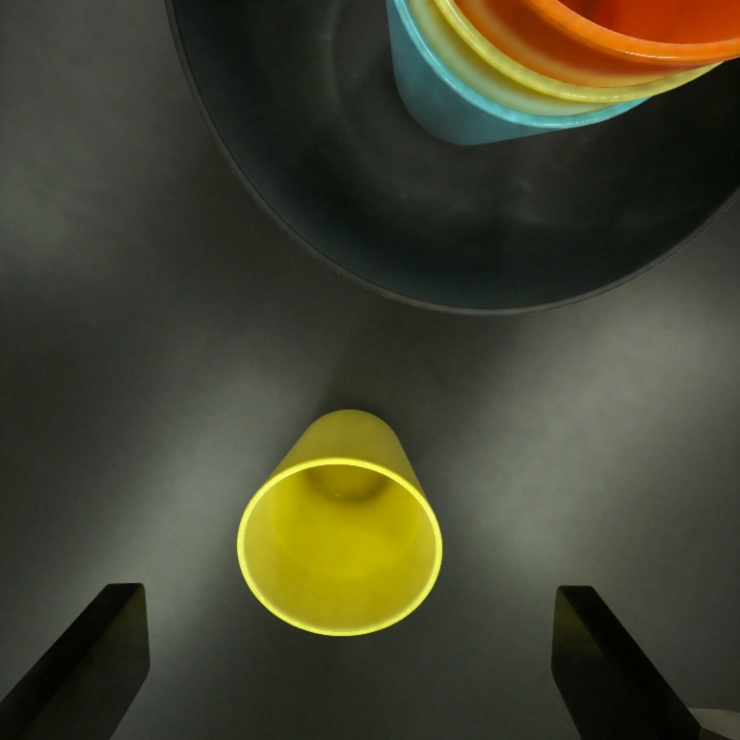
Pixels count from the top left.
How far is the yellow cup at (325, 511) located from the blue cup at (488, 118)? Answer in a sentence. The yellow cup at (325, 511) and the blue cup at (488, 118) sit about 7.8 inches from each other.
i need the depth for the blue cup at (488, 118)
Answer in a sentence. The distance from the camera to the blue cup at (488, 118) is 4.2 inches.
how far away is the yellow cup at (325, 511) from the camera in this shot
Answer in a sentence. The range from the camera to the yellow cup at (325, 511) is 9.6 inches.
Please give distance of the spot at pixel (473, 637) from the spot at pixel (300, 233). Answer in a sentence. The vector from the spot at pixel (473, 637) to the spot at pixel (300, 233) has a length of 10.7 inches.
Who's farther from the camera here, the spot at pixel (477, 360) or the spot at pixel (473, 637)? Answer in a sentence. Given the spot at pixel (477, 360) and the spot at pixel (473, 637), the farther one from the lens is the spot at pixel (473, 637).
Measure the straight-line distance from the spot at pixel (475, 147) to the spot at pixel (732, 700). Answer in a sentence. Between the spot at pixel (475, 147) and the spot at pixel (732, 700), the distance is 14.8 inches.
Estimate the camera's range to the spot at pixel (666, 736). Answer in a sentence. From where the picture was taken, the spot at pixel (666, 736) is about 2.4 inches away.
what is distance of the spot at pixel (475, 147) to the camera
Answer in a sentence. The spot at pixel (475, 147) has a depth from the camera of 7.1 inches.
